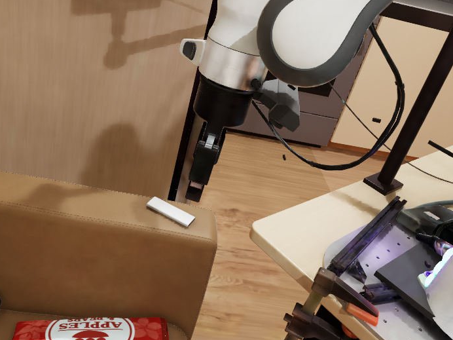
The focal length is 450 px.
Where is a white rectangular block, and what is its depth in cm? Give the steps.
Pixel: (175, 216)
Edge pixels: (149, 200), (192, 222)
Size in the image = sqrt((192 - 149)^2 + (222 - 200)^2) = 48 px
Real size ≈ 9.3 cm
Distance = focal length * real size / size in the image = 450 * 9.3 / 48 = 87.2 cm
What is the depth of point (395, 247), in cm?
84.1
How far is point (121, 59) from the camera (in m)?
1.191
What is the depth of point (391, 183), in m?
1.027
